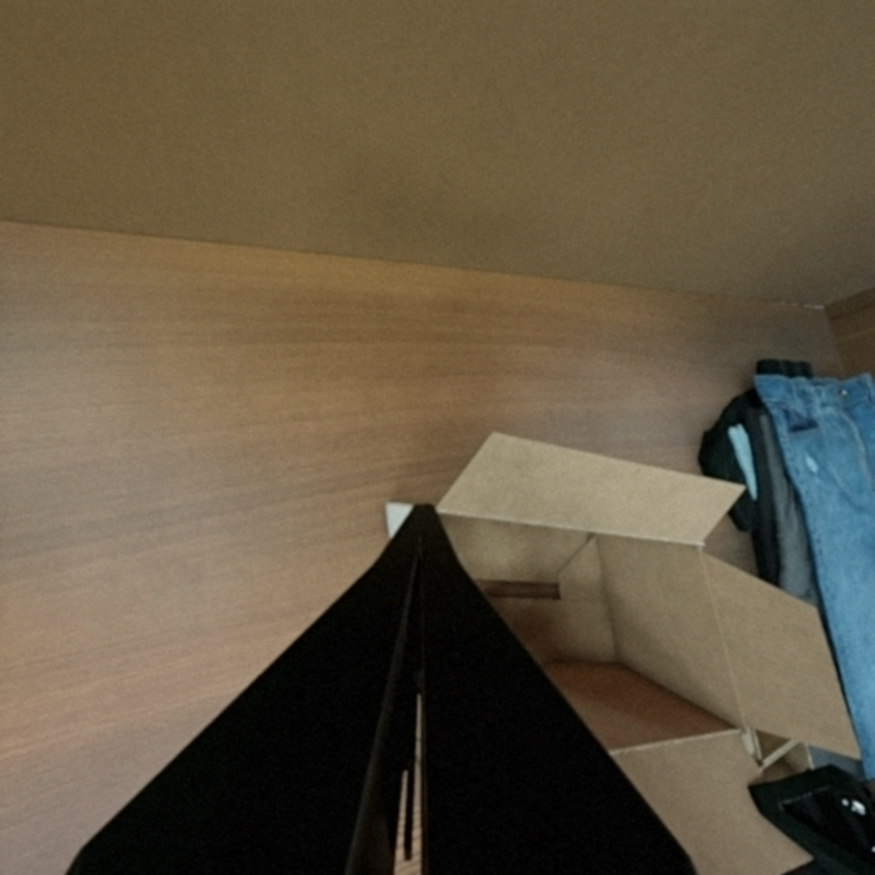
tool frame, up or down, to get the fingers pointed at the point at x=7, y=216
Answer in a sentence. To aim directly at the point at x=7, y=216, the end effector must shift, in its own frame, up.
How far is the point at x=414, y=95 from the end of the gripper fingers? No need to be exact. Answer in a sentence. The gap between the jaw tips and the point at x=414, y=95 is about 27 centimetres.
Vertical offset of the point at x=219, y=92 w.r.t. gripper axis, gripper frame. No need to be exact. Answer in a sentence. Looking through the wrist camera, the vertical separation between the gripper's forward line and the point at x=219, y=92 is 15 centimetres up.
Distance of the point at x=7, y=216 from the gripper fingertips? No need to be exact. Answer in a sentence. The gap between the jaw tips and the point at x=7, y=216 is about 40 centimetres.
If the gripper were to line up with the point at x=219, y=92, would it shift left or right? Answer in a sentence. To reach the point at x=219, y=92, the hand has to go left.
